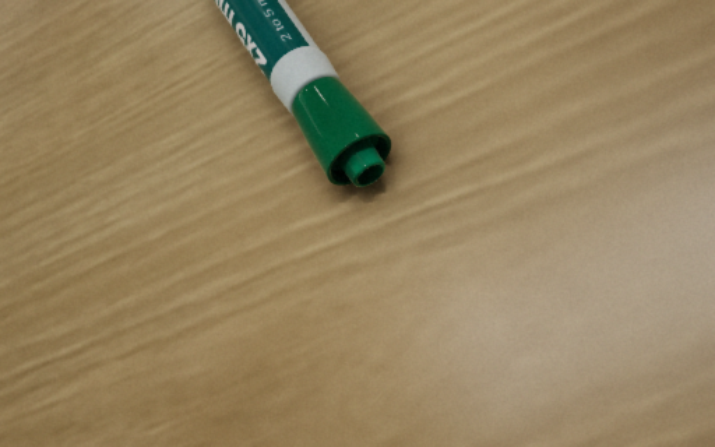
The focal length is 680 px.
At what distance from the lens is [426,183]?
172 millimetres

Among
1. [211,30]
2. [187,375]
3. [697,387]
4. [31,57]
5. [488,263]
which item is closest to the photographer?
[697,387]

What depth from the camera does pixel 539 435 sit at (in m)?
0.146

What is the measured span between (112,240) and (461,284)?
109 mm

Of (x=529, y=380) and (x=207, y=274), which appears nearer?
(x=529, y=380)

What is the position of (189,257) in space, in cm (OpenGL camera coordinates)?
(-4.8, -1.0, -19.3)

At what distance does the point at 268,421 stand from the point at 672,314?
98 mm

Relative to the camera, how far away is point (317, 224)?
7.12 inches

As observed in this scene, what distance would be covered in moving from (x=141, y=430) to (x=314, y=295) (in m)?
0.061

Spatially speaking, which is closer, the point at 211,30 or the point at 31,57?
the point at 211,30

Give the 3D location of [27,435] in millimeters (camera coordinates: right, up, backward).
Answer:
(-96, -62, -197)

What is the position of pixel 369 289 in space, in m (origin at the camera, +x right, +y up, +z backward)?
(0.003, -0.017, -0.170)

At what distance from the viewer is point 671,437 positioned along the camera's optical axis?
5.39 inches

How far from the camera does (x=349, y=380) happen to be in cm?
16.5

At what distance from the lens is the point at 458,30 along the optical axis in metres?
0.181

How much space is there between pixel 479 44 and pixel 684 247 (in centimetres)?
7.2

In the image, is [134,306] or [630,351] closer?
[630,351]

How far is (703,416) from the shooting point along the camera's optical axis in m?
0.136

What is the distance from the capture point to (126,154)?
21.3 centimetres

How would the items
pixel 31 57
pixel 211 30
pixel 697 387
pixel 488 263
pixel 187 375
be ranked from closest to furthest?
1. pixel 697 387
2. pixel 488 263
3. pixel 187 375
4. pixel 211 30
5. pixel 31 57

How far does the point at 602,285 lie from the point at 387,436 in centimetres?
6.0

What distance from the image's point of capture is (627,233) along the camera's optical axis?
0.151m

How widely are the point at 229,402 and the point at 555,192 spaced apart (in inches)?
3.85
